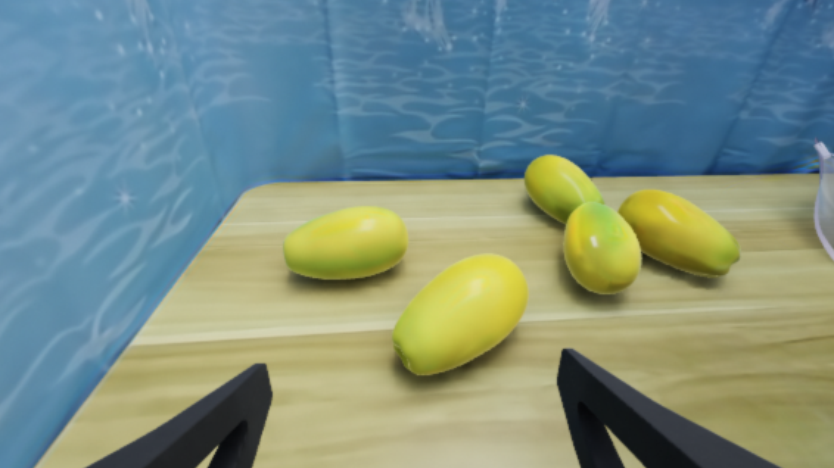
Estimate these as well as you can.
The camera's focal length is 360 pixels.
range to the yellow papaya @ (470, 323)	237 mm
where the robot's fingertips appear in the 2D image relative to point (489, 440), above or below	above
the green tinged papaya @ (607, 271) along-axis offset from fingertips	169 mm
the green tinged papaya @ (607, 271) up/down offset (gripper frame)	down by 69 mm
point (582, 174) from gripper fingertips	370 mm
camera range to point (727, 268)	335 mm
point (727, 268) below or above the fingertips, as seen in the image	above
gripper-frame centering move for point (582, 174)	right by 190 mm and down by 24 mm
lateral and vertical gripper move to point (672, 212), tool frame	right by 244 mm and down by 40 mm
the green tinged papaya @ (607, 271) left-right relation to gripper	right
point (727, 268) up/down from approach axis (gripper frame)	down by 85 mm
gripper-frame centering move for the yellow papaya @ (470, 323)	right by 32 mm and down by 69 mm
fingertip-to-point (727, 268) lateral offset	right by 286 mm
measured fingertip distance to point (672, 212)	336 mm
